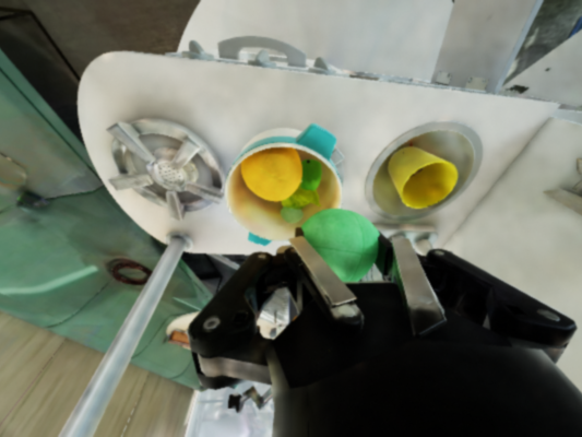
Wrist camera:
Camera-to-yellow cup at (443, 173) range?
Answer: 28.6 cm.
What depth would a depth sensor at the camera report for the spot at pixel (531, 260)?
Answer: 24.5 cm.
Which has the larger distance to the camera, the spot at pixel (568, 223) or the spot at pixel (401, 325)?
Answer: The spot at pixel (568, 223).
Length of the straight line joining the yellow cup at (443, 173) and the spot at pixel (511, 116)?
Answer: 9.2 cm.
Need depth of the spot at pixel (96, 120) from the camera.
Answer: 25.0 cm.
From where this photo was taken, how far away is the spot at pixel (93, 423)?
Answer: 20.6 cm.
